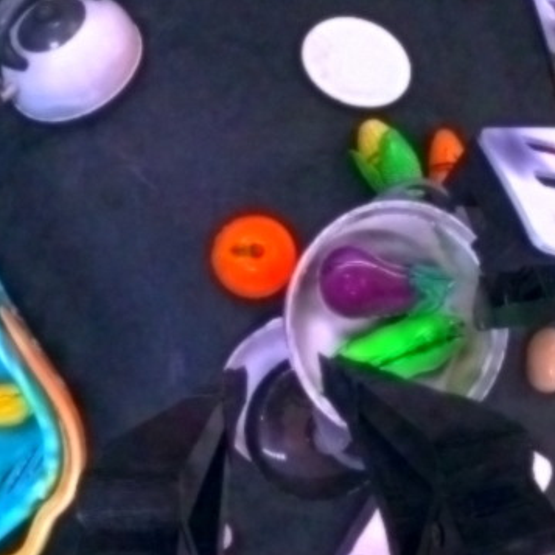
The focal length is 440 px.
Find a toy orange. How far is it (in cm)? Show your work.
Position in the image: (269, 252)
Endpoints: (212, 257), (295, 257)
Apparent size = 295 − 212 = 83 px
Real size ≈ 5.6 cm
Distance = focal length × real size ÷ apparent size = 440 × 5.6 ÷ 83 = 29.7 cm
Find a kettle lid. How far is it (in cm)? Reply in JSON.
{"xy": [47, 27], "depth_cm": 23.2}
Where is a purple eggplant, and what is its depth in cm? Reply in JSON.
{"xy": [333, 261], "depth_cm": 21.8}
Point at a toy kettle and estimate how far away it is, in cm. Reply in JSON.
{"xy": [101, 62], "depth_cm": 26.8}
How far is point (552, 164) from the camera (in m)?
0.111
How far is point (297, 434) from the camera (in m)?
0.305
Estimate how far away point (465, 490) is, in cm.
7.3
